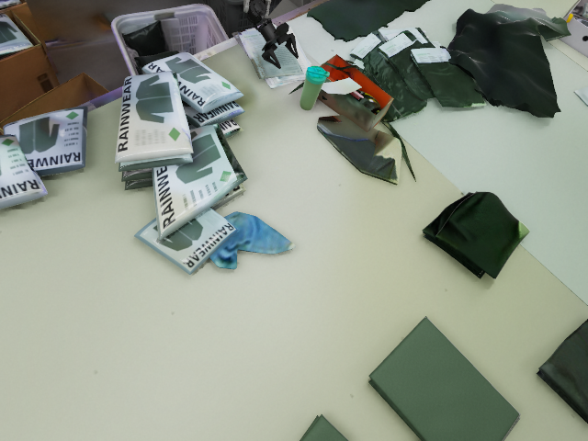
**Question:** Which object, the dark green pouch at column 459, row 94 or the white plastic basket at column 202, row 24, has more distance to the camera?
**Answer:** The white plastic basket lies farther out.

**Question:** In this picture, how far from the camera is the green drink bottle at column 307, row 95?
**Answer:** Roughly 1.54 m.

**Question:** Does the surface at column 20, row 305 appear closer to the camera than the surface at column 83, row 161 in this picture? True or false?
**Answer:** True.

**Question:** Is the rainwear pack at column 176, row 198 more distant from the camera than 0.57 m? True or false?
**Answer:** True.

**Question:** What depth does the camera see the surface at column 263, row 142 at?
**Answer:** Approximately 1.51 m.

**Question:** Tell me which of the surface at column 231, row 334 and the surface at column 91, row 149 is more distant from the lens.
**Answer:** The surface at column 91, row 149, it's more distant.

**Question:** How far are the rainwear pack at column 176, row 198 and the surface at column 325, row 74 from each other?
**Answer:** Estimated: 0.71 m.

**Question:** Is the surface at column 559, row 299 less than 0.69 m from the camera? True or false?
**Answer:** False.

